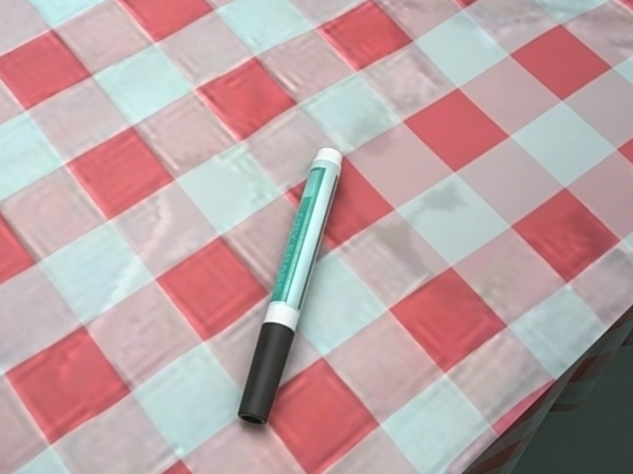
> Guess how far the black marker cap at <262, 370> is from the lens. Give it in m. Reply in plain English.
Maybe 0.380 m.
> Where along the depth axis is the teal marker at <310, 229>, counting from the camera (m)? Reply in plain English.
Maybe 0.417 m.
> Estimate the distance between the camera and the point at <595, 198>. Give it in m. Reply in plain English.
Roughly 0.456 m.
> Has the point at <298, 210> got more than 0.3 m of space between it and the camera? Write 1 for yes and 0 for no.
1
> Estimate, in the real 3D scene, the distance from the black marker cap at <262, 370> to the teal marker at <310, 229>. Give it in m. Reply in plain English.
approx 0.076 m
